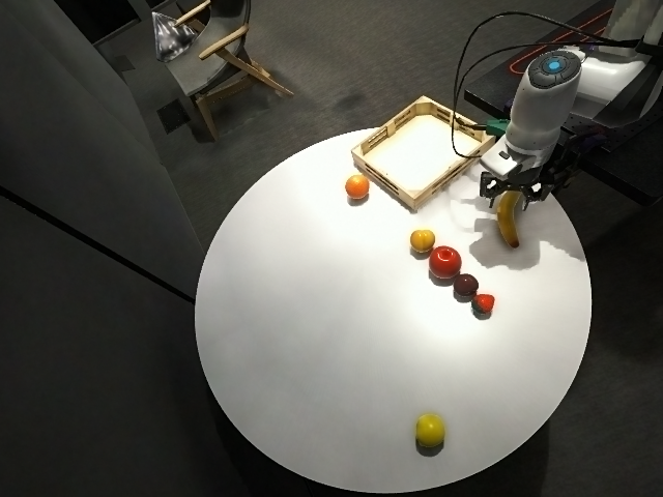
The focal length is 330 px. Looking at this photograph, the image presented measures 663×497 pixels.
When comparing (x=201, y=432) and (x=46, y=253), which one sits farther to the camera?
(x=201, y=432)

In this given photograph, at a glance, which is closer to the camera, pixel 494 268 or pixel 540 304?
pixel 540 304

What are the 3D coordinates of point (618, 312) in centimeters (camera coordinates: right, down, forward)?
(114.2, 25.3, 130.6)

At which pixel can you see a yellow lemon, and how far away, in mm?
(433, 435), 602 mm

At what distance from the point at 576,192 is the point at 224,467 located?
1.856m

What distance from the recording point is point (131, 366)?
0.809 meters

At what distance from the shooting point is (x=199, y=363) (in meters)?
1.118

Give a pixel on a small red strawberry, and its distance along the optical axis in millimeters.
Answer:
[484, 304], 702 millimeters

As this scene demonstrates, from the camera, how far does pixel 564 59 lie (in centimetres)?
49.6

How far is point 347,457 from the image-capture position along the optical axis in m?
0.665

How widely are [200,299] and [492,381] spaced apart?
30.29 inches

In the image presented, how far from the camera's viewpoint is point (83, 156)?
4.331 feet

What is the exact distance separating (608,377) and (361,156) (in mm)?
1220

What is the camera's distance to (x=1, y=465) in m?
0.454

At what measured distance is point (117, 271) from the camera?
1.011m

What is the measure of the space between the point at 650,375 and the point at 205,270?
5.219ft

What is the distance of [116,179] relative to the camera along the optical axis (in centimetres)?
148.8

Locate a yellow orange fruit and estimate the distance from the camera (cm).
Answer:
(423, 236), 79.9 cm

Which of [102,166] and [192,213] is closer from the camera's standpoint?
[102,166]

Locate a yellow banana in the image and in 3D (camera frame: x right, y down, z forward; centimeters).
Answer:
(508,211), at (42.7, -8.9, 79.5)

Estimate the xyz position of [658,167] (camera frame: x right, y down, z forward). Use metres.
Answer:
(0.780, -0.194, 0.785)

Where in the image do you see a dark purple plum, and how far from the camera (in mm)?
(468, 287), 724 mm

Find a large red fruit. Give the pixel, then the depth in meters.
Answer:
(444,259), 0.743 meters
